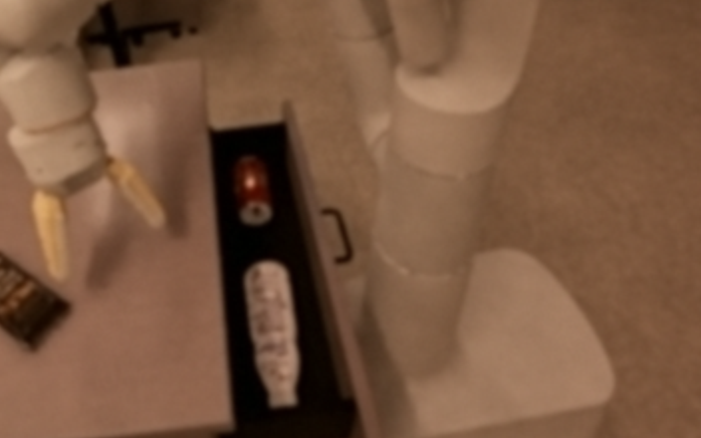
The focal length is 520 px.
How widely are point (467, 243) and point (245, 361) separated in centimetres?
35.7

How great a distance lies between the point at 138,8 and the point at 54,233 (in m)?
2.022

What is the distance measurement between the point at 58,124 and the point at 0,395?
282 millimetres

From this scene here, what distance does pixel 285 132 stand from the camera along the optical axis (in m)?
0.950

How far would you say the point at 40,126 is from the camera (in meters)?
0.403

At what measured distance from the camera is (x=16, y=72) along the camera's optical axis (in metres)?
0.378

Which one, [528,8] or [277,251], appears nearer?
[528,8]

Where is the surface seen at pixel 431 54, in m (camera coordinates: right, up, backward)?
(0.084, 0.180, -0.579)

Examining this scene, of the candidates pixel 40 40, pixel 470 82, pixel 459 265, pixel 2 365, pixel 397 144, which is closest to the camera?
pixel 40 40

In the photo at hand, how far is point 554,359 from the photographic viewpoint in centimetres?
121.6

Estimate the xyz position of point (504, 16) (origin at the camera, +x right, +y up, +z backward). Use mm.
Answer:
(153, 208, -554)

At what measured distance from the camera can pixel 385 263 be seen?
2.898ft

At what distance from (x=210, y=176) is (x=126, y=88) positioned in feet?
0.821

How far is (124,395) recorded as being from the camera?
0.503 m

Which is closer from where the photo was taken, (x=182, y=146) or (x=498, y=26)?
(x=498, y=26)

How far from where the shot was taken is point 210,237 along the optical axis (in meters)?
0.618

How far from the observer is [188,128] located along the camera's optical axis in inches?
28.59
